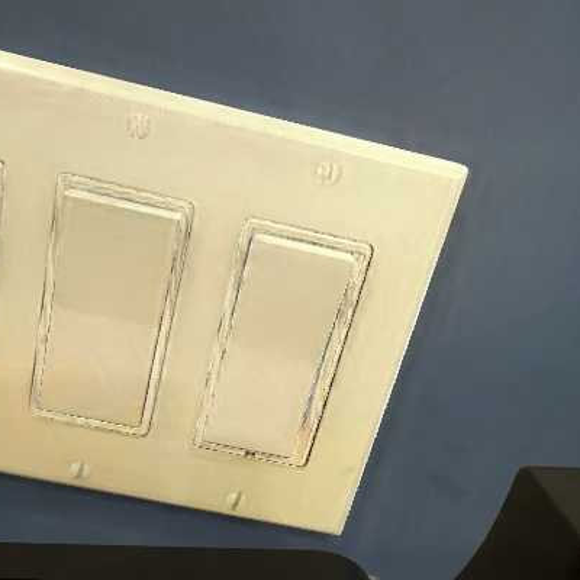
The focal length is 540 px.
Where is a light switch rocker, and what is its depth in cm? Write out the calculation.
Position in the image: (96, 231)
Opposite edges: (53, 298), (160, 319)
Apparent span = √((160 − 53)² + (319 − 298)²) = 109 px
True span ≈ 2.8 cm
Depth = focal length × true span / apparent span = 540 × 2.8 / 109 = 13.9 cm
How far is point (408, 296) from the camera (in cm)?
14.1
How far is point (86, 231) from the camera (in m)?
0.13
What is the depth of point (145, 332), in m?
0.14
